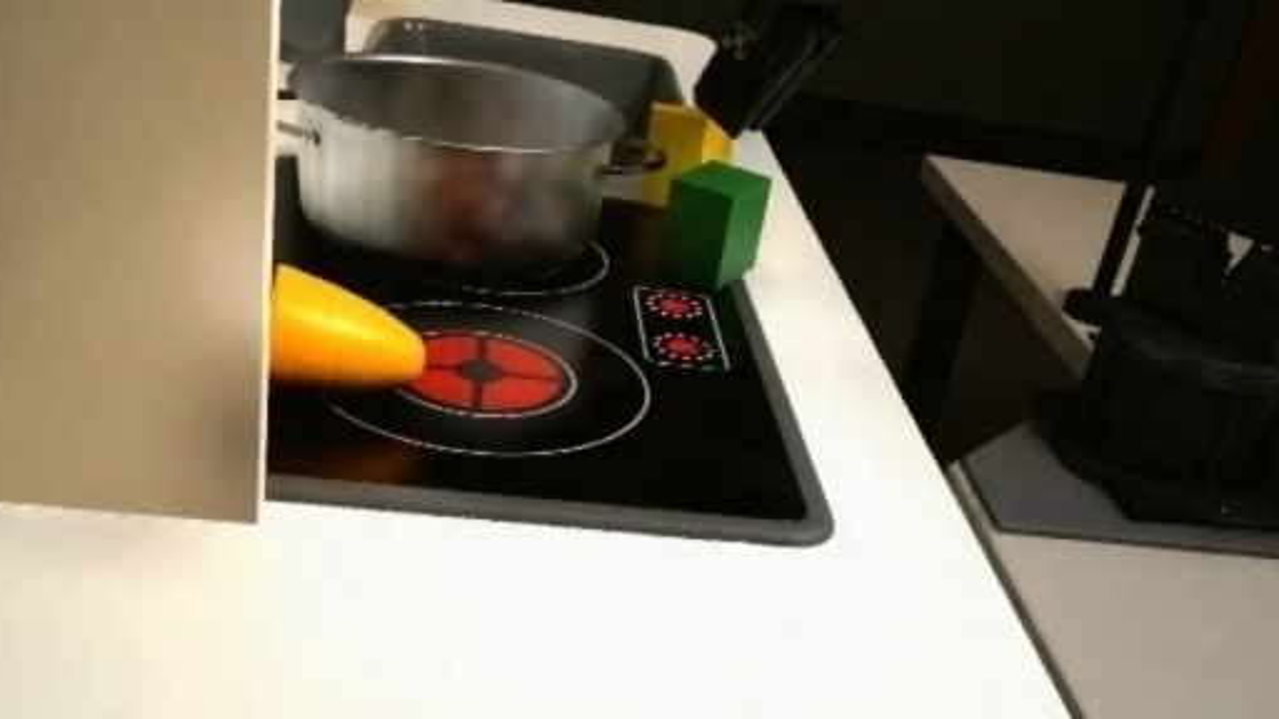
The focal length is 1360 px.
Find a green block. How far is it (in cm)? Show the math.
Location: (708, 223)
Edge pixels: (699, 285), (724, 164)
Size in the image = √((724 − 699)² + (285 − 164)²) = 124 px
Real size ≈ 5.0 cm
Distance = focal length × real size / size in the image = 1360 × 5.0 / 124 = 54.8 cm
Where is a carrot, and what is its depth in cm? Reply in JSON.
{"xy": [358, 360], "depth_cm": 37.9}
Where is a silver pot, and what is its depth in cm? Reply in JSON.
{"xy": [525, 203], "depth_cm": 46.9}
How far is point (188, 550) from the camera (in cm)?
32.5
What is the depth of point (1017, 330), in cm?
217.5
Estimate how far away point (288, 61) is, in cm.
70.6
